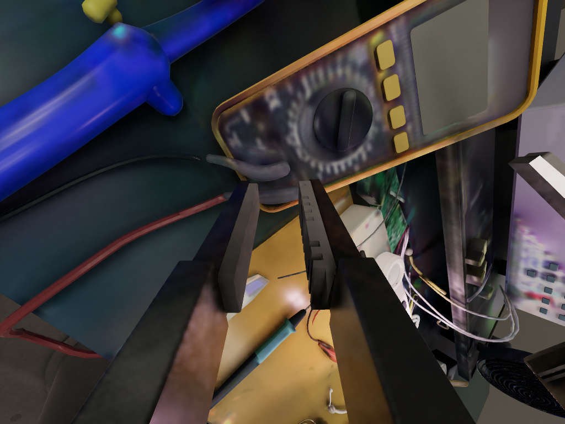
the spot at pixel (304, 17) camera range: 7 inches
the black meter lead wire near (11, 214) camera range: 4 inches
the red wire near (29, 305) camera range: 4 inches
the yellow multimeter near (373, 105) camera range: 5 inches
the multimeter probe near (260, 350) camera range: 8 inches
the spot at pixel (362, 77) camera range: 5 inches
